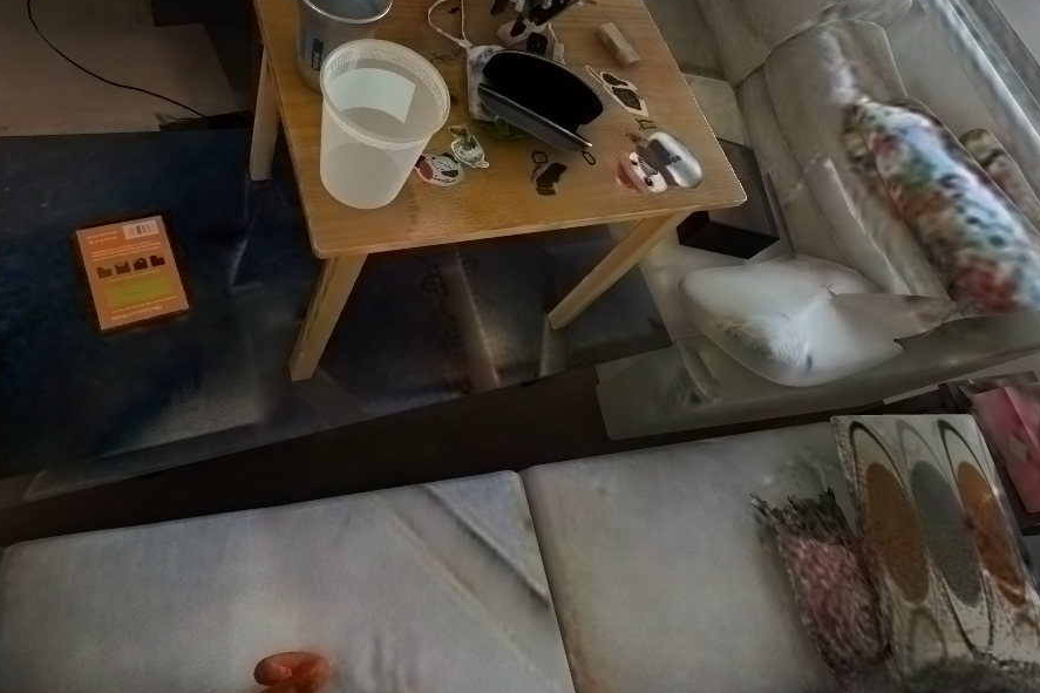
Prompt: Please tell me how long the translucent plastic container is. In inches, please. Round it. Just the number.
Response: 6

Prompt: What distance separates the translucent plastic container from the camera? In inches, please. Round it. Just the number.
Response: 24

Prompt: From the translucent plastic container at 388,86, how far is the multicoloured pillow at 937,204? In inches, please. Round it. Just the number.
Response: 58

